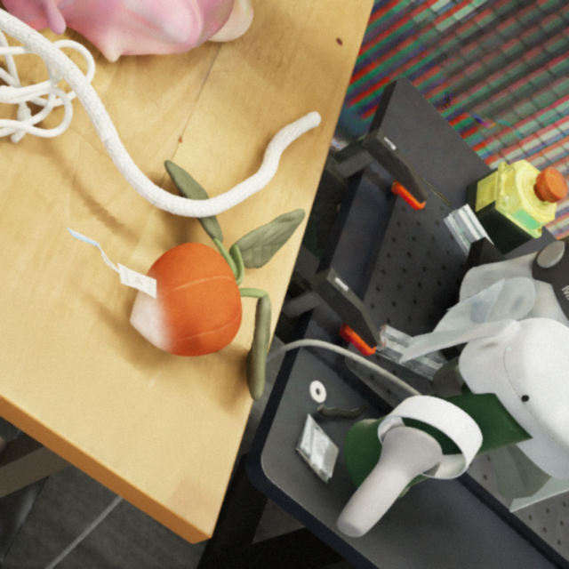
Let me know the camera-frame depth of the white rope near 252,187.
956mm
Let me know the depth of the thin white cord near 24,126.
840mm
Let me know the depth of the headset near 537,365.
1018mm
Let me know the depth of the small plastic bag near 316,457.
1102mm
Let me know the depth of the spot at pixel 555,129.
2291mm
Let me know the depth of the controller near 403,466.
1043mm
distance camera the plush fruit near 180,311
830mm
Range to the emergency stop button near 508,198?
1417mm
